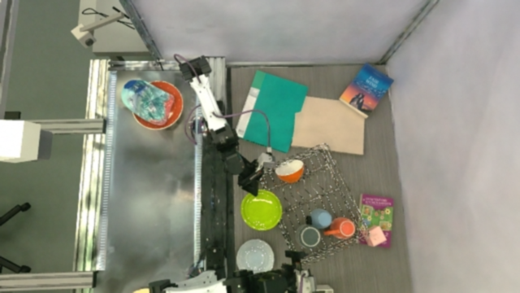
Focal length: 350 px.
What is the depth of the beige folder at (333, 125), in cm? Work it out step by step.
Actual size ≈ 30.2 cm
Edges: (295, 120), (363, 129)
Size in pixels = √((363 − 295)² + (129 − 120)²) = 69 px
Depth = focal length × actual size ÷ size in pixels = 350 × 30.2 ÷ 69 = 153.2 cm
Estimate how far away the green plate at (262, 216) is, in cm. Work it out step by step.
Actual size ≈ 15.0 cm
Edges: (261, 189), (261, 230)
Size in pixels = 230 − 189 = 41 px
Depth = focal length × actual size ÷ size in pixels = 350 × 15.0 ÷ 41 = 128.0 cm
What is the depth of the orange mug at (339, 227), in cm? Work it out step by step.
Actual size ≈ 7.9 cm
Edges: (337, 237), (342, 217)
Size in pixels = √((342 − 337)² + (237 − 217)²) = 21 px
Depth = focal length × actual size ÷ size in pixels = 350 × 7.9 ÷ 21 = 131.7 cm
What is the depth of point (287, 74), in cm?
157.5
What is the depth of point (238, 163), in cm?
110.8
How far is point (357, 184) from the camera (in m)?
1.482
